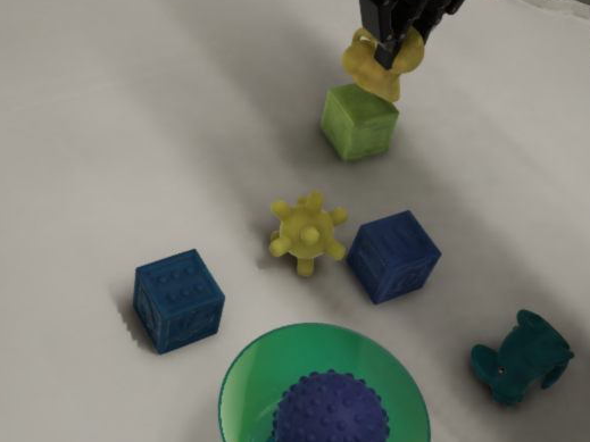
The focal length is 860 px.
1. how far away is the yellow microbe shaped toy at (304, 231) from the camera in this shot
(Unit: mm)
732
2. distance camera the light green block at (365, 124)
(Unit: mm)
845
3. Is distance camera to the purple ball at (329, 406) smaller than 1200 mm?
Yes.
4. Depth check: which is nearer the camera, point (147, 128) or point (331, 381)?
point (331, 381)
